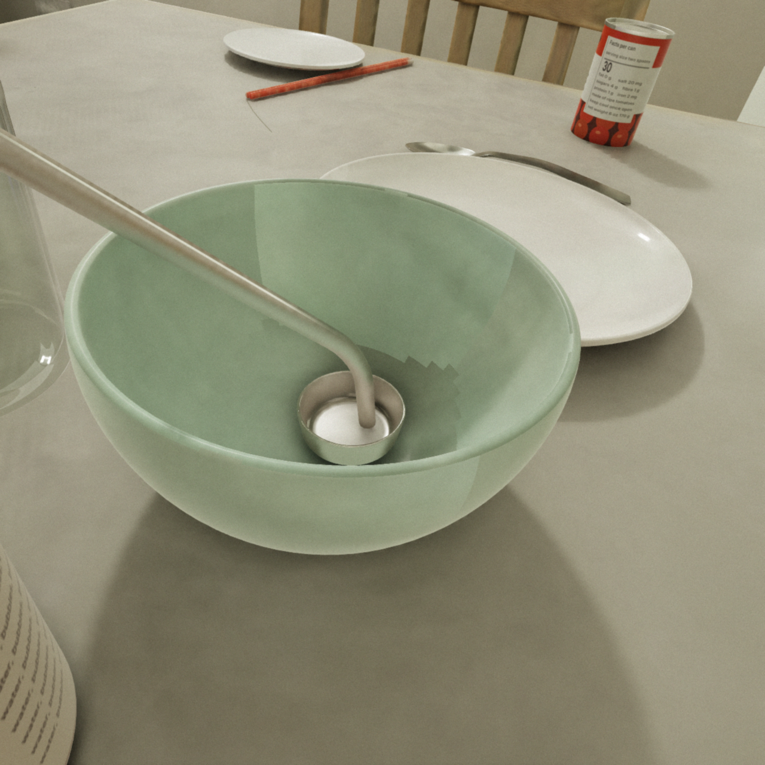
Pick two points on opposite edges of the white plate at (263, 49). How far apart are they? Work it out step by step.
True span ≈ 13.7 cm
Edges: (222, 41), (365, 57)
Span in the image = √((365 − 222)² + (57 − 41)²) = 144 px
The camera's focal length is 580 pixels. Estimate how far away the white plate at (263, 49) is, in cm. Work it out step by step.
Depth = focal length × true span / span in the image = 580 × 13.7 / 144 = 55.2 cm
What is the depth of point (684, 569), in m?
0.191
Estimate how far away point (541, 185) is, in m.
0.387
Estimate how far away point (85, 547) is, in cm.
17.2
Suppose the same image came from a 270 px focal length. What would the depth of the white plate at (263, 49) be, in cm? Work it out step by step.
Depth = focal length × true span / span in the image = 270 × 13.7 / 144 = 25.7 cm
